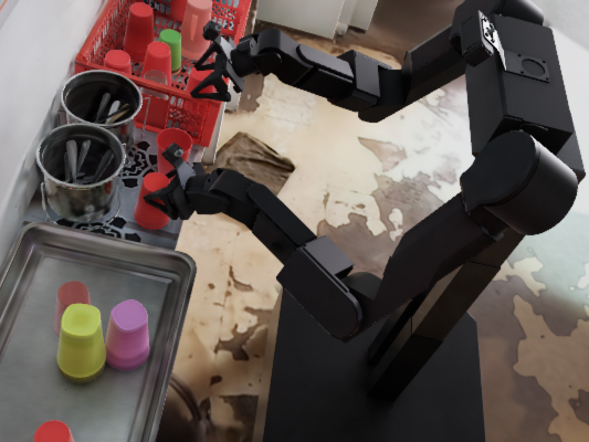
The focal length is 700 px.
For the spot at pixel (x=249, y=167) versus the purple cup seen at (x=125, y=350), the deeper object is the spot at pixel (x=249, y=167).
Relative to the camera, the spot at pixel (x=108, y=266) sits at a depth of 137cm.
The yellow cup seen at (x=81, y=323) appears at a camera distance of 112cm.
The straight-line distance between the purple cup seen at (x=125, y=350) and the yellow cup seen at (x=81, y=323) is 11cm.
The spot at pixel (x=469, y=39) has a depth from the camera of 106cm.
